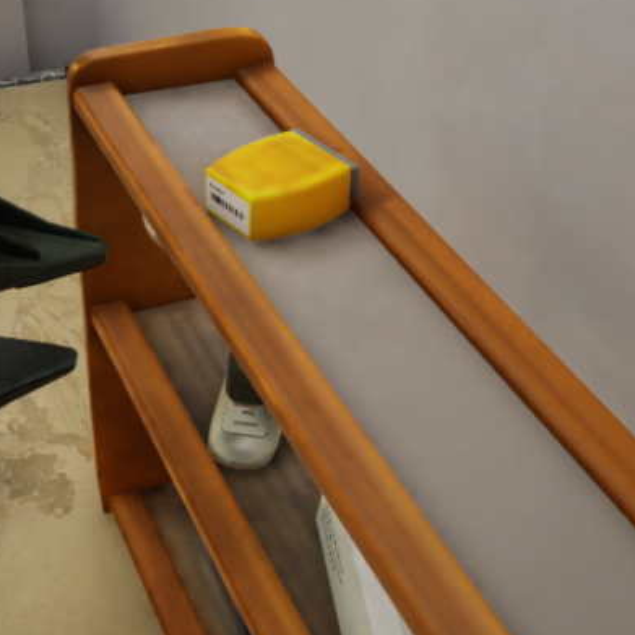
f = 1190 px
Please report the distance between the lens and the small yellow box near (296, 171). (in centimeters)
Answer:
49 centimeters
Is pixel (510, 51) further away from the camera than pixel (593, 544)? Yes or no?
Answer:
yes
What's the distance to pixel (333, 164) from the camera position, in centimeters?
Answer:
50 centimeters
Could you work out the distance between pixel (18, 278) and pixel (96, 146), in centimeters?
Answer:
14 centimeters
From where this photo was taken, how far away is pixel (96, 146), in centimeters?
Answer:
60 centimeters
